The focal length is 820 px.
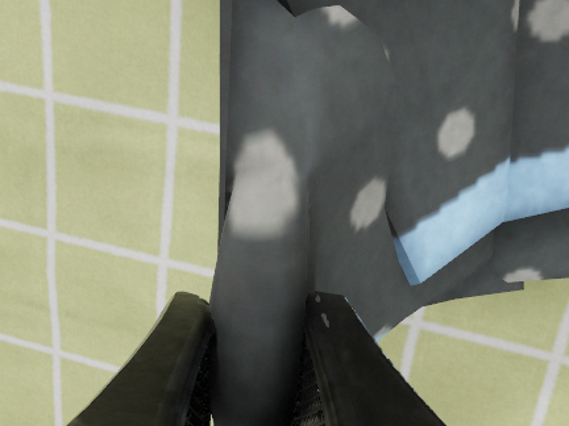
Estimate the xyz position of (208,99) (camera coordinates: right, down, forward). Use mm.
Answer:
(-21, -31, 224)

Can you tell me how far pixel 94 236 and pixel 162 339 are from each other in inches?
6.44

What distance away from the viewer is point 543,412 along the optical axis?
23.9cm

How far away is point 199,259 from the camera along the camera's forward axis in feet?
0.816

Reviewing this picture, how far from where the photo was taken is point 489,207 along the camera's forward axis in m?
0.160

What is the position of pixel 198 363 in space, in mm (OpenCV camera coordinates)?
(-10, 18, 96)

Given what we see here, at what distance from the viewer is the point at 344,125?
4.85 inches

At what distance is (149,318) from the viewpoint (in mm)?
264

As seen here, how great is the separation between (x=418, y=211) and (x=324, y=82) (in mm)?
39

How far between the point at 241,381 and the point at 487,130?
0.072m

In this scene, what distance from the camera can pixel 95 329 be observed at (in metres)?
0.273

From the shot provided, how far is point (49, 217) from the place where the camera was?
0.845ft

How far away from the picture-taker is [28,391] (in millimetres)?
295

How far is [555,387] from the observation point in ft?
0.768

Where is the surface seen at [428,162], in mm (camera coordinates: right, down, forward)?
(25, -9, 146)
